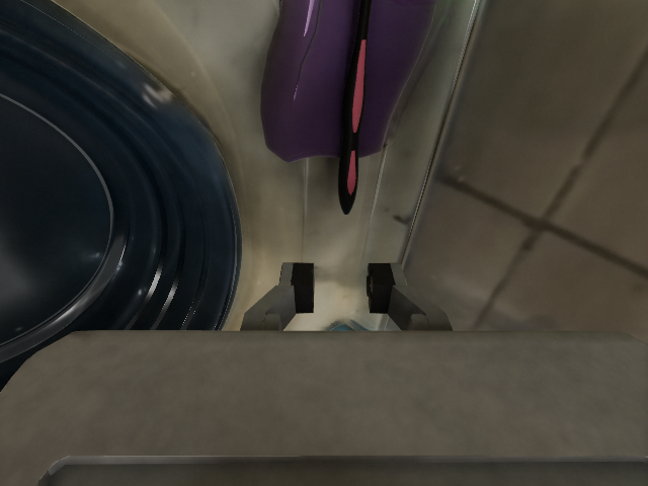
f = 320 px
> Is point (423, 233) inside 20 centimetres of the manipulator's finger tips? Write 1 for yes and 0 for no.
1
> How far past the fingertips, in the pointing direction, is point (502, 82)? In centimetres, please. Tell me briefly.
Roughly 8.6 centimetres.
> How far must you still advance to be level with point (504, 245)? In centimetres, please. Tell me briefly.
Roughly 6.0 centimetres ahead of the tips.
> Please say whether point (504, 245) lies to the right of the robot's hand. Write 1 for yes and 0 for no.
1
> For alignment with point (502, 82), would you move the gripper left or right? Tell me briefly.
Hmm, right.
